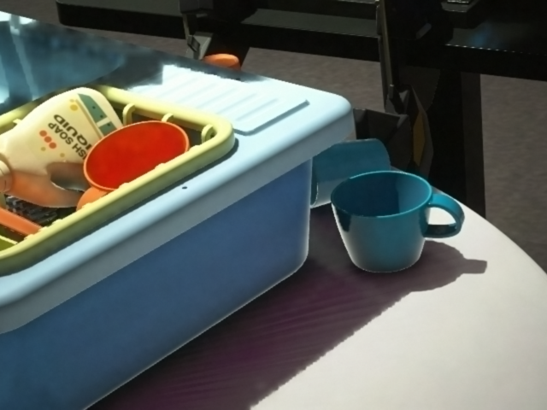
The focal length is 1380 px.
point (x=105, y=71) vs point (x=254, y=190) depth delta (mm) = 171
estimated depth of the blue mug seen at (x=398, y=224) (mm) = 765
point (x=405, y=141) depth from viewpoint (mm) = 1230
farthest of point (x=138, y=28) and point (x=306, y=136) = point (x=138, y=28)
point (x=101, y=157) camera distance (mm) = 751
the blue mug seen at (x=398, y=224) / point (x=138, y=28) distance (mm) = 682
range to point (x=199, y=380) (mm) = 712
